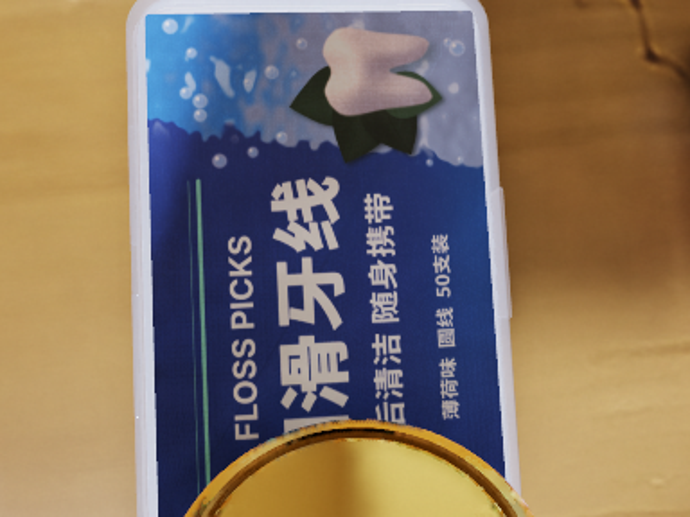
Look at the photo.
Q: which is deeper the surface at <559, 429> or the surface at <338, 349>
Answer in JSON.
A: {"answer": "surface at <559, 429>"}
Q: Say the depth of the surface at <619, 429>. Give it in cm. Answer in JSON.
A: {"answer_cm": 15.3}
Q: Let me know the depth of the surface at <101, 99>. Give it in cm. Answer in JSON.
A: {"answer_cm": 15.2}
